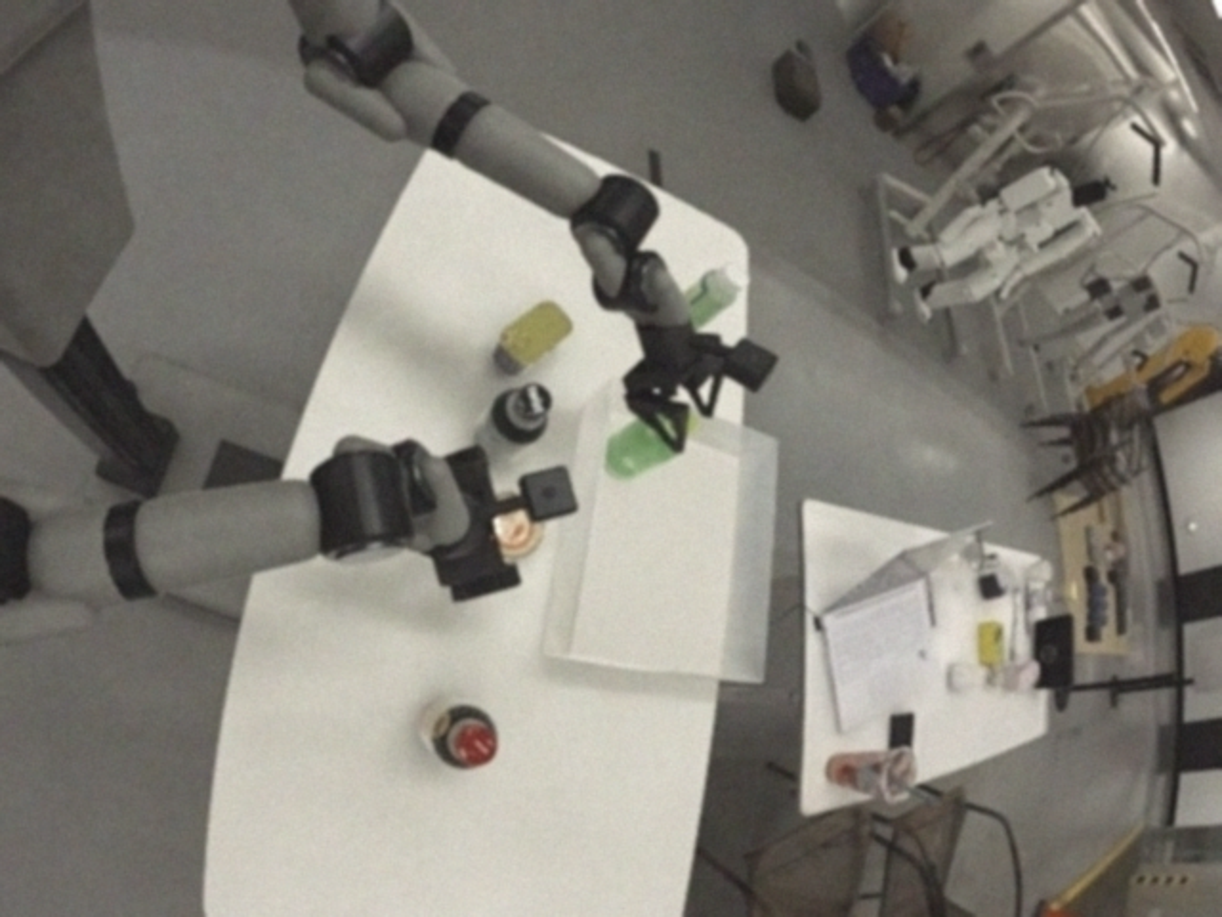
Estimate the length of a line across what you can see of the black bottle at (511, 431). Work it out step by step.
Real span ≈ 6.4 cm
Edges: (486, 406), (528, 448)
Span in the image = √((528 − 486)² + (448 − 406)²) = 59 px
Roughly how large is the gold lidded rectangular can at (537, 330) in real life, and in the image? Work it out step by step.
Real span ≈ 11.0 cm
Edges: (496, 364), (563, 311)
Span in the image = √((563 − 496)² + (364 − 311)²) = 85 px
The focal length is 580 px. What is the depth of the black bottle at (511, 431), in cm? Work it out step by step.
Distance from the camera = focal length × real span / span in the image = 580 × 6.4 / 59 = 62.9 cm
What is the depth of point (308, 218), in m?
1.435
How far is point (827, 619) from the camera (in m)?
0.989
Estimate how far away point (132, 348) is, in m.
1.112
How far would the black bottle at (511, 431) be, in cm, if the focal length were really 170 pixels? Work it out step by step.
Distance from the camera = focal length × real span / span in the image = 170 × 6.4 / 59 = 18.4 cm
